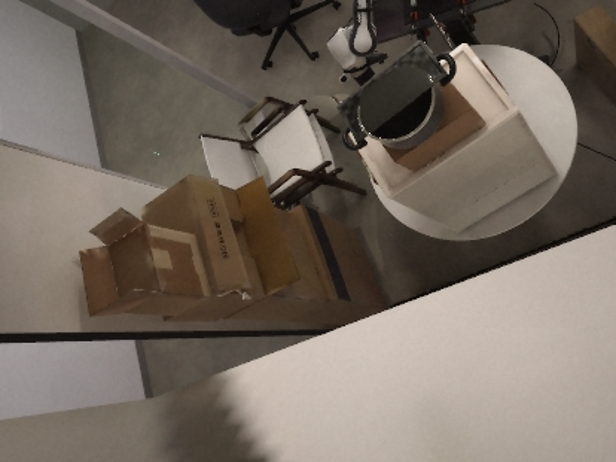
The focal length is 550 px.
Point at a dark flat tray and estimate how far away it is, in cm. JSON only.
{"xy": [411, 75], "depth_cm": 155.6}
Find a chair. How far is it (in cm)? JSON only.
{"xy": [298, 139], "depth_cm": 329.0}
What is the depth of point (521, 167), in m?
2.043
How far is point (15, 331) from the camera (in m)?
1.778
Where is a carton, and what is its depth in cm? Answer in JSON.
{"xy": [161, 282], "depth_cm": 191.9}
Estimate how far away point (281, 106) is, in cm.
325.3
